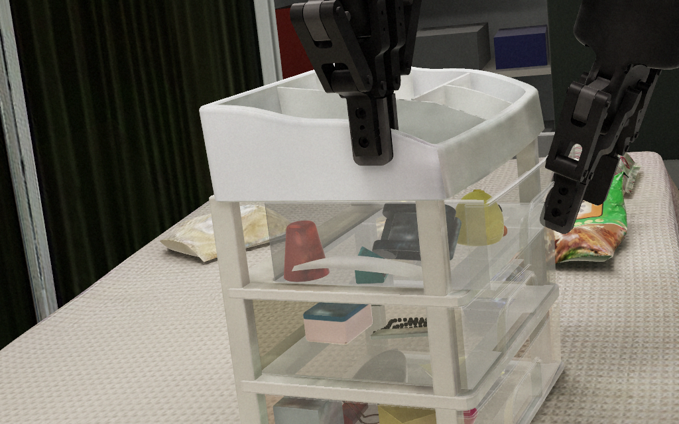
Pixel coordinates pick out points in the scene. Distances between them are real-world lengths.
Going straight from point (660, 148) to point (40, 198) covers 1.51 m.
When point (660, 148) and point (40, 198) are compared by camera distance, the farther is point (660, 148).
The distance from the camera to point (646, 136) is 2.57 m.
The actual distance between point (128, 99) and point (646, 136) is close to 1.30 m.
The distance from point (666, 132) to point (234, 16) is 1.10 m.
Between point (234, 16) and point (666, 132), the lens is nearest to point (234, 16).
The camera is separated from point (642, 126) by 2.57 m.
